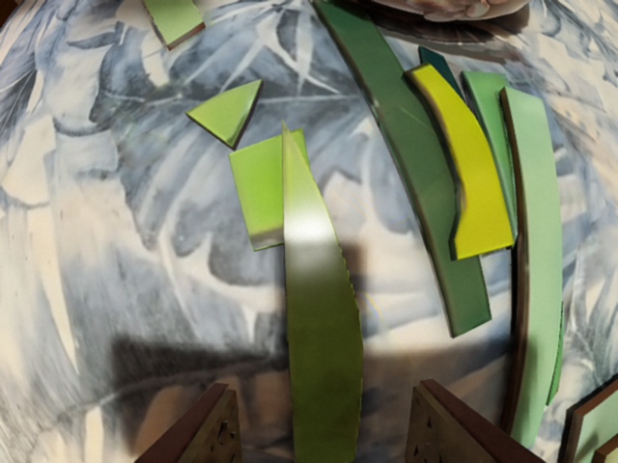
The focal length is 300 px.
Horizontal alignment with the yellow-green tile strip at [477, 226] requires moving which way, left or right? right
How far forward along the approach axis does the light green tile strip at [171, 15] sit relative to the gripper's fingertips (centimeters)? 3.3cm
For this image, determine the depth of the dark green tile strip at [353, 30]. In centimeters, please. 10.5cm
Align with the dark green tile strip at [353, 30]: left or right? right
